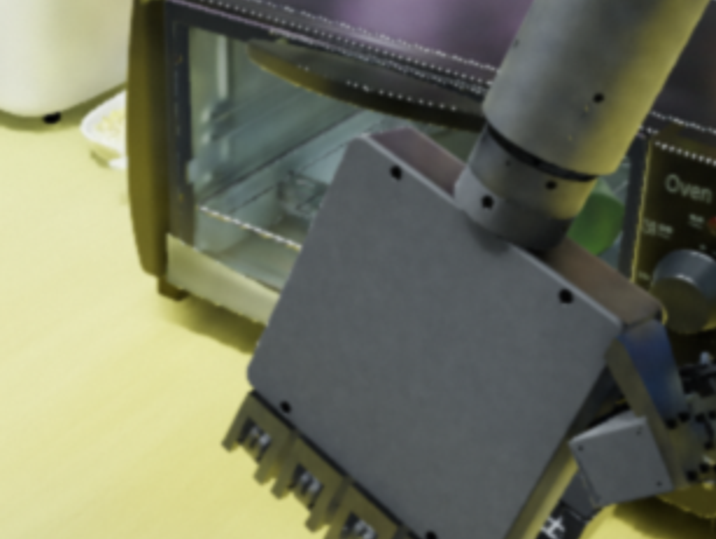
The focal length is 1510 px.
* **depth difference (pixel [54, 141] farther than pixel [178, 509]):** 34.5 centimetres
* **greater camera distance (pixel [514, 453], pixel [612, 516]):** pixel [612, 516]
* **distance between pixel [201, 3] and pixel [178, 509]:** 25.9 centimetres
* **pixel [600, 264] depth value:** 54.5 centimetres
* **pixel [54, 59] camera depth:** 108.5 centimetres
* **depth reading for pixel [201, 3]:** 77.9 centimetres
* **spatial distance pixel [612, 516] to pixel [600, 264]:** 25.0 centimetres
